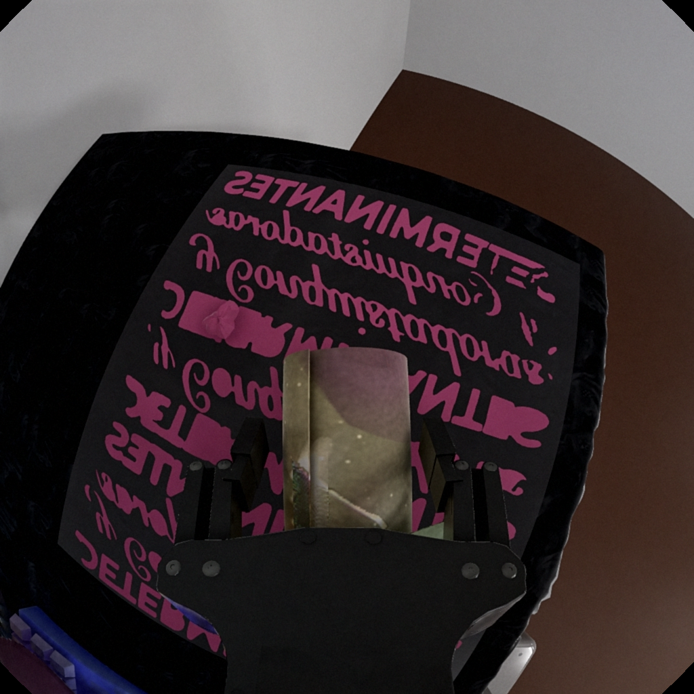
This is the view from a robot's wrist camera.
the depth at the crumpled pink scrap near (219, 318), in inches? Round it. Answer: The z-distance from the camera to the crumpled pink scrap near (219, 318) is 6 inches.
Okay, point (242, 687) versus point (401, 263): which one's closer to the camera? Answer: Point (242, 687) and point (401, 263) differ in depth, and the closer of them is point (242, 687).
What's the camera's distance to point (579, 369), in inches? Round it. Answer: From the lens, point (579, 369) is about 6 inches away.
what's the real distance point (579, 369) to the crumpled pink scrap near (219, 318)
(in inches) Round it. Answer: Between point (579, 369) and the crumpled pink scrap near (219, 318), the distance is 8 inches.
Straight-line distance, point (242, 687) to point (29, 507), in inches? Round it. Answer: The vector from point (242, 687) to point (29, 507) has a length of 10 inches.
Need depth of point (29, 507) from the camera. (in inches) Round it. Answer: The camera is separated from point (29, 507) by 5 inches.
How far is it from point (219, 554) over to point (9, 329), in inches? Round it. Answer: Point (219, 554) and point (9, 329) sit about 12 inches from each other.
